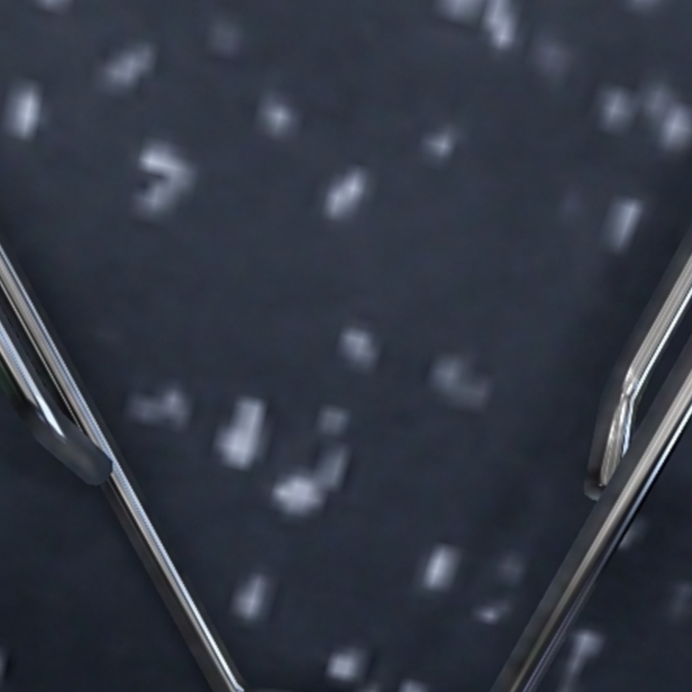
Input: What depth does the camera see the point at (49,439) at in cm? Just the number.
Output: 10.6
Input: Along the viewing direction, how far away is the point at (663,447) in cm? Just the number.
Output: 10.3
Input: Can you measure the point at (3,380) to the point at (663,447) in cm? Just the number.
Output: 6.2
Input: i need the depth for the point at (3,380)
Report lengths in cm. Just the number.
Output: 10.3
